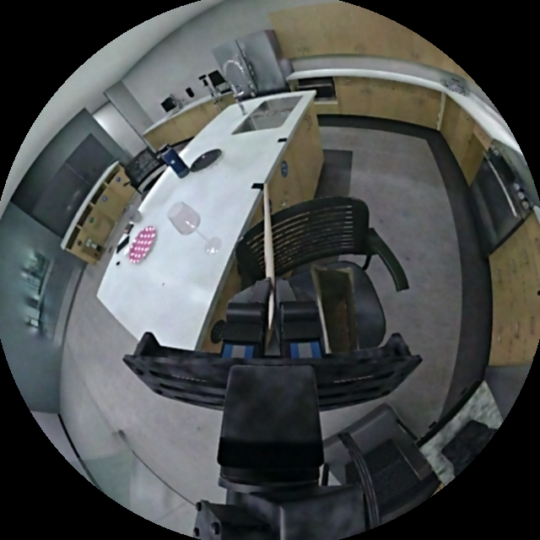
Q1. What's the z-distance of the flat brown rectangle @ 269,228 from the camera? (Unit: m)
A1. 0.184 meters

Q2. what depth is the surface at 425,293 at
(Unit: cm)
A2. 113.8 centimeters

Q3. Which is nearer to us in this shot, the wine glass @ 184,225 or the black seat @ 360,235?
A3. The wine glass

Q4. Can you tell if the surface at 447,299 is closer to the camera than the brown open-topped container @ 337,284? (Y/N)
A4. N

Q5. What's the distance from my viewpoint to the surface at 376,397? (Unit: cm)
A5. 8.6 centimeters

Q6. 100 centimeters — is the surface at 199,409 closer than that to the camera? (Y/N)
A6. N

